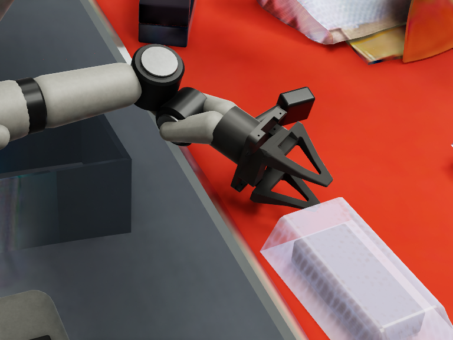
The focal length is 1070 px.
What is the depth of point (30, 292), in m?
1.93
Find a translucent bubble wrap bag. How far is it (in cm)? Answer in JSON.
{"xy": [384, 304], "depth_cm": 113.2}
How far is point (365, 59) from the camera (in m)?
1.56
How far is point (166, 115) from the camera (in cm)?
128.4
